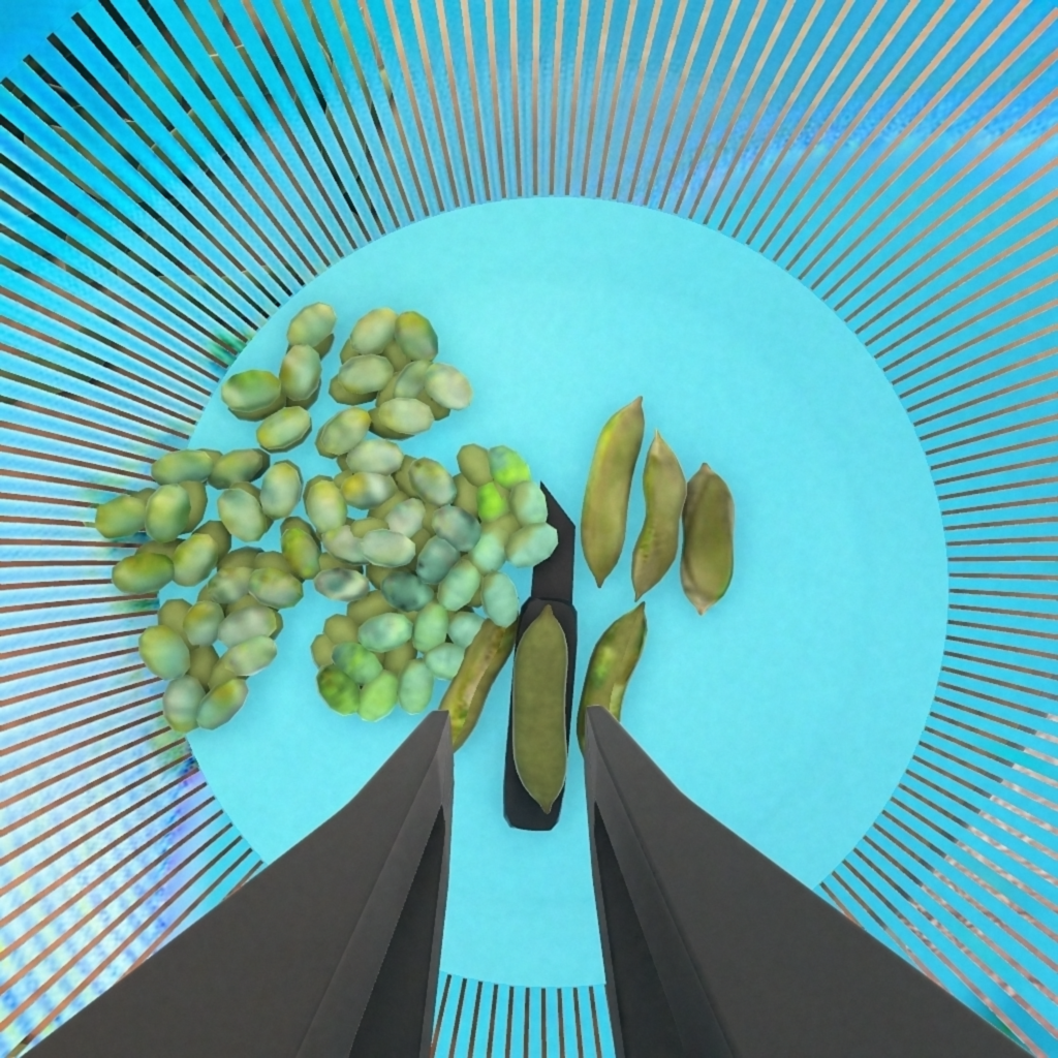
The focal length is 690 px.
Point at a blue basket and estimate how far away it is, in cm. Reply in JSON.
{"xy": [555, 356], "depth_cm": 18.6}
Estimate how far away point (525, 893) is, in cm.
18.7
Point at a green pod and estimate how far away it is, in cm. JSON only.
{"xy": [608, 543], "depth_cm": 17.6}
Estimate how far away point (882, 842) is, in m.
0.174
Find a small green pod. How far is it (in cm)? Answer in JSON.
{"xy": [706, 524], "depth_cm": 17.6}
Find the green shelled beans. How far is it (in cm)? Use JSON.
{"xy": [408, 382], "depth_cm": 17.4}
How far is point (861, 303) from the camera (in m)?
0.171
